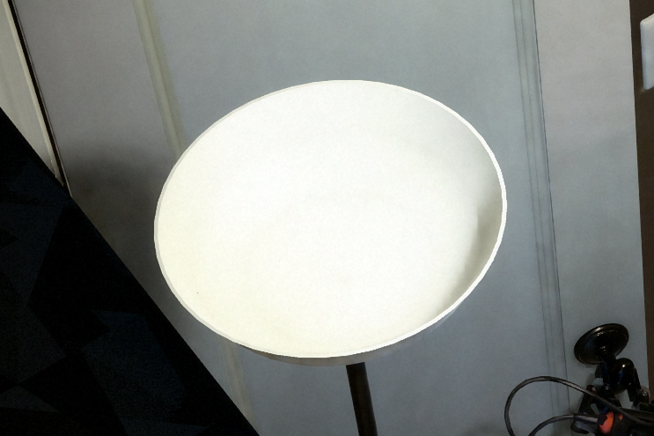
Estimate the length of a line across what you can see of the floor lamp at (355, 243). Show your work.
Real size ≈ 26.6 cm
Opposite edges: (194, 140), (457, 308)
Apparent size = √((457 − 194)² + (308 − 140)²) = 312 px
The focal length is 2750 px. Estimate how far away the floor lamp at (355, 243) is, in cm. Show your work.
Distance = focal length × real size / apparent size = 2750 × 26.6 / 312 = 234.5 cm
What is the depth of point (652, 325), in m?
3.581
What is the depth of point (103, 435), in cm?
171.1
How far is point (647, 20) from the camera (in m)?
3.133
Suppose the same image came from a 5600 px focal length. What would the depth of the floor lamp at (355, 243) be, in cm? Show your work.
Distance = focal length × real size / apparent size = 5600 × 26.6 / 312 = 477.4 cm
